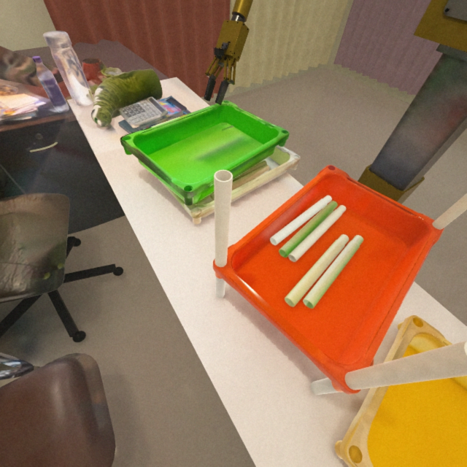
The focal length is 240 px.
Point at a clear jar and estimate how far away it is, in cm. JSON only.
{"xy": [60, 51], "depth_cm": 89.5}
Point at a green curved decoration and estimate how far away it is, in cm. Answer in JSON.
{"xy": [105, 103], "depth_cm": 94.6}
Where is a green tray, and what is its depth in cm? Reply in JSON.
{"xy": [175, 155], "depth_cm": 77.4}
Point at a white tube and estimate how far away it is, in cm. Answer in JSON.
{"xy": [224, 200], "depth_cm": 29.7}
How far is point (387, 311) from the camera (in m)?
0.413
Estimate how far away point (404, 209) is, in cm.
57.3
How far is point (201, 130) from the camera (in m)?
0.867
